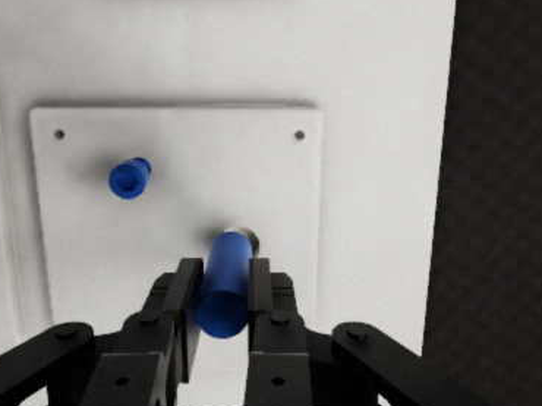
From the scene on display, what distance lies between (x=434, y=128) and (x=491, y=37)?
4.0 cm

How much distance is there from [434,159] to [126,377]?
150mm

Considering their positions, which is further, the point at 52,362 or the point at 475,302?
the point at 475,302

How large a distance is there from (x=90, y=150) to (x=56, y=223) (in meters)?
0.033

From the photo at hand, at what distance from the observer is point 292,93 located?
0.196 metres

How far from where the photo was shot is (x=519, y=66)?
20.0 centimetres

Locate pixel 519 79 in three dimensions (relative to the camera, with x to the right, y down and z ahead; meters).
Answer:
(0.097, -0.048, 0.201)

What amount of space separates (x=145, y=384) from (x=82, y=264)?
0.123m

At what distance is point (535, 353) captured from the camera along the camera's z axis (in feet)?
0.784

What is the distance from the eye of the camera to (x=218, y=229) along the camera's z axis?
203 mm

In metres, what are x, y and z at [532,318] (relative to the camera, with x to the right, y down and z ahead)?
(0.116, 0.051, 0.234)

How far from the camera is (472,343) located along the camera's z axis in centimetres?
23.7

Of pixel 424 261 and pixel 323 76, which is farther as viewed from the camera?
pixel 424 261

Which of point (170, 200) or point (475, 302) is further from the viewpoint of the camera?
point (475, 302)

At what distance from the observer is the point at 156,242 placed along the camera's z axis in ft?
0.671

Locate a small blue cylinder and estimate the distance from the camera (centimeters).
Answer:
(123, 185), 18.2 centimeters

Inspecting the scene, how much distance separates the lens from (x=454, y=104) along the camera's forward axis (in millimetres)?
204

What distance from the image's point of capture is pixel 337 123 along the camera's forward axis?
20.0 centimetres
